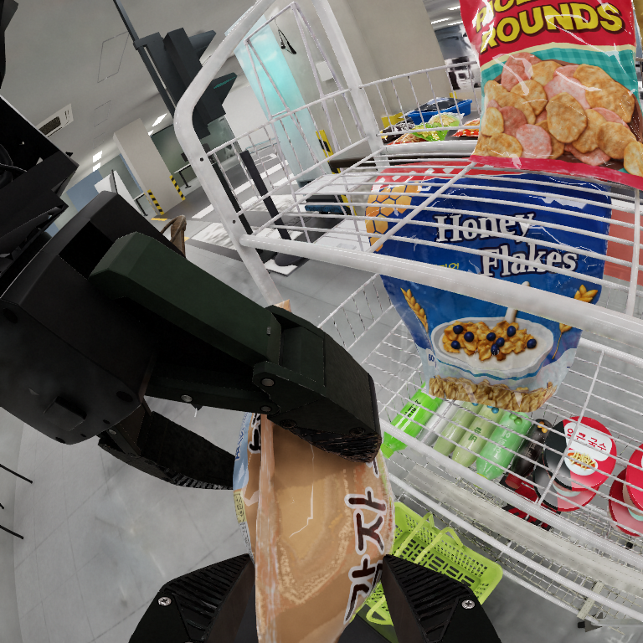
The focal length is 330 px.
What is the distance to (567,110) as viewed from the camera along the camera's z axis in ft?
0.509

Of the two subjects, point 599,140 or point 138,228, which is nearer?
point 138,228

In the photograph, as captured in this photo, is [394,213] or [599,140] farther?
[394,213]

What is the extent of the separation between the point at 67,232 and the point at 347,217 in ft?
0.790

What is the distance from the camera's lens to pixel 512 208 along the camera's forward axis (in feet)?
0.862

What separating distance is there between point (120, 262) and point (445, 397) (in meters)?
0.404

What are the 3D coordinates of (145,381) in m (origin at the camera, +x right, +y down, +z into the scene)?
(-0.045, 0.015, 0.076)

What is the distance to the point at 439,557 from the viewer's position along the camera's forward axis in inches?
28.27

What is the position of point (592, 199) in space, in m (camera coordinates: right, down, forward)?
(0.253, -0.114, 0.223)

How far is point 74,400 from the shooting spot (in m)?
0.074

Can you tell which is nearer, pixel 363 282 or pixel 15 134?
pixel 15 134

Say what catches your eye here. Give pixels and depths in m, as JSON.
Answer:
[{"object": "snack rack", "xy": [501, 295], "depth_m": 0.142}, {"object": "green basket", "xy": [495, 575], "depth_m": 0.512}]

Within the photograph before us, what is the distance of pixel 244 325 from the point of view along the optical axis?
89mm

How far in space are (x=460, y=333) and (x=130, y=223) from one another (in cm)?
33.3

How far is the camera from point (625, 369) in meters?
0.835

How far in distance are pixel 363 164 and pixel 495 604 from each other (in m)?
1.513

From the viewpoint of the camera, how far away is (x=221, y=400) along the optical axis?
96 mm

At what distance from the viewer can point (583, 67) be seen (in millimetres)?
131
